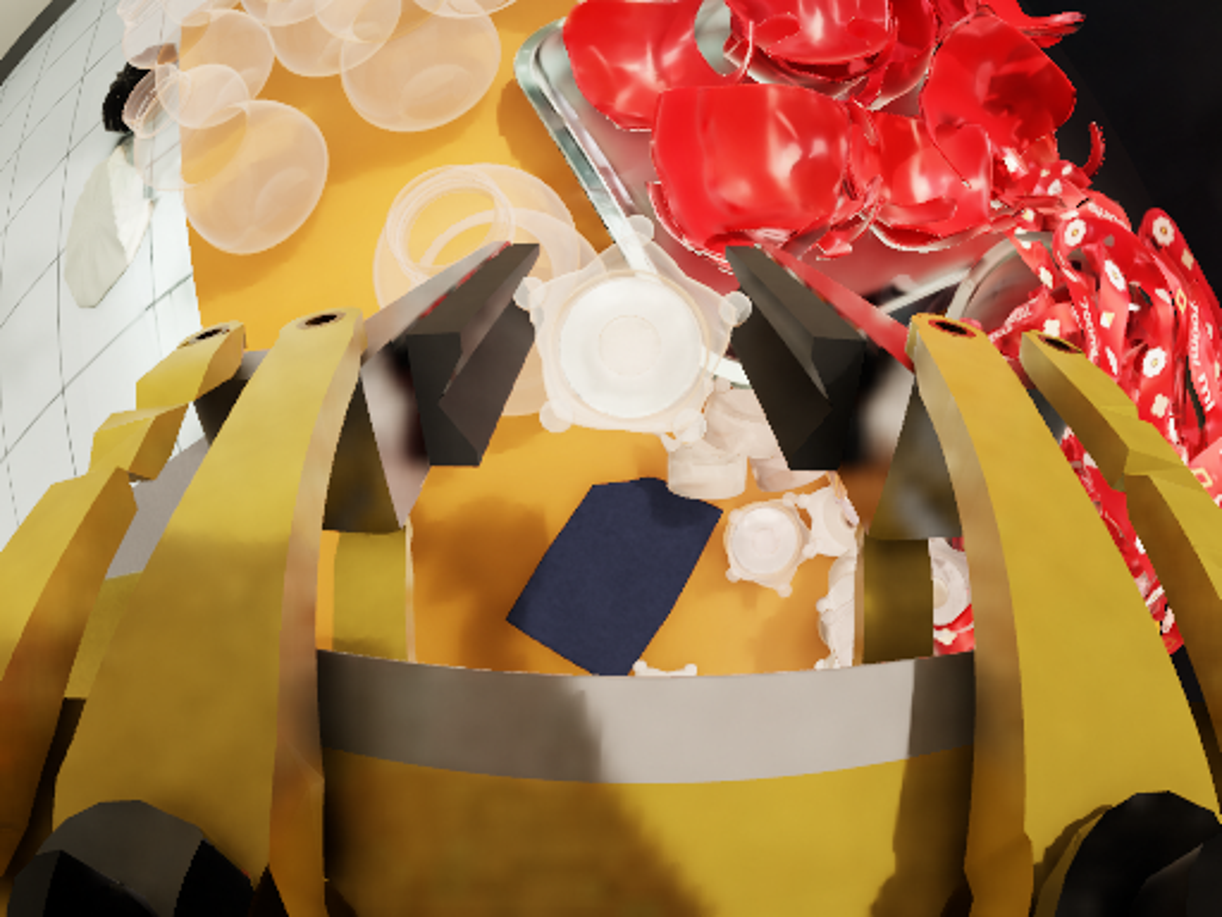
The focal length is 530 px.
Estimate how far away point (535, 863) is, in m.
0.015
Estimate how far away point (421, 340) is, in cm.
6.4
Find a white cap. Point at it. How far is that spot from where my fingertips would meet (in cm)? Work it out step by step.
Where the fingertips would meet: pixel (632, 280), depth: about 12.6 cm
White cap: pixel (645, 352), depth: about 12.7 cm
Forward = object depth - fingertip depth = 12.7 - 12.6 = 0.1 cm
Right of the fingertips: about 0.3 cm
Down from the fingertips: about 1.8 cm
Total distance = sqrt(forward^2 + right^2 + down^2) = sqrt(0.1^2 + 0.3^2 + 1.8^2) = 1.8 cm
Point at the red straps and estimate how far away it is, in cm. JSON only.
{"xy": [1156, 371], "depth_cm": 15.5}
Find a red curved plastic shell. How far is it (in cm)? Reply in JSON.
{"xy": [984, 79], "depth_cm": 20.5}
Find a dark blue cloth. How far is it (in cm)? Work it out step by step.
Location: (633, 593)
Opposite edges: (558, 533), (675, 603)
Size in pixels = sqrt((675 - 558)^2 + (603 - 533)^2) = 136 px
True size: about 7.2 cm
Depth = focal length * true size / size in pixels = 530 * 7.2 / 136 = 28.1 cm
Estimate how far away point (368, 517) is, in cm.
6.1
